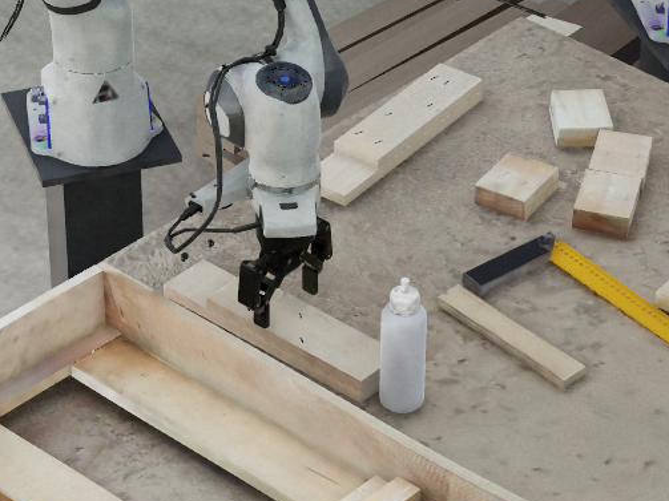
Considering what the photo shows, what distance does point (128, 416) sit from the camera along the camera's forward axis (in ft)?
10.608

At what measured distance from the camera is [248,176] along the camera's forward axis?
10.725ft

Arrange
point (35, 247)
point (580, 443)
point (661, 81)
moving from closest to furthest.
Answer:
point (580, 443) → point (661, 81) → point (35, 247)

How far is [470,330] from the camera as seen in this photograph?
3.387 m

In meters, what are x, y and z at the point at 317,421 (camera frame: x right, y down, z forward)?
(-0.020, 0.201, 3.095)

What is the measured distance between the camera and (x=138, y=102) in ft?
11.978

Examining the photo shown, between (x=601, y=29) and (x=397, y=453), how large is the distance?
2278 mm

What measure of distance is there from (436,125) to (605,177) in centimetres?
27.2

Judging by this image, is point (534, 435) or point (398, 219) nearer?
point (534, 435)

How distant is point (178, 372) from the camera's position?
3.239 m

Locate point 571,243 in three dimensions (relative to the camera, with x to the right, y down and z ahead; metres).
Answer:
(0.318, -0.009, 3.544)

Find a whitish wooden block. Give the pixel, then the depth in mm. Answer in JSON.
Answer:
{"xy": [589, 109], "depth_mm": 3751}

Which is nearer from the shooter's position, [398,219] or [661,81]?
[398,219]

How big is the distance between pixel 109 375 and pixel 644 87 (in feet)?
3.413

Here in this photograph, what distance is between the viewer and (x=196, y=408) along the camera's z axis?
10.439ft

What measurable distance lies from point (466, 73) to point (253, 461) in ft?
3.037

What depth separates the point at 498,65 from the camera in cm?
390.6

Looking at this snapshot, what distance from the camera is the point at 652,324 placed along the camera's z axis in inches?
133.55
